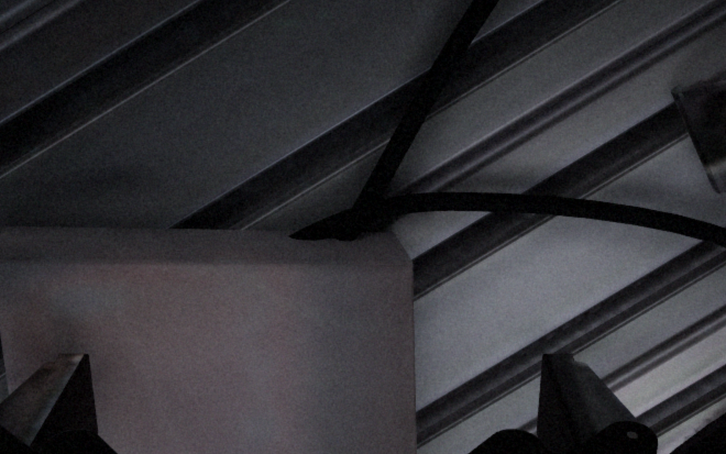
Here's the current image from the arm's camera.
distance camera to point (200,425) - 8 inches
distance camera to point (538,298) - 10 inches
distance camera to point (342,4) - 8 inches
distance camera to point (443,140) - 9 inches
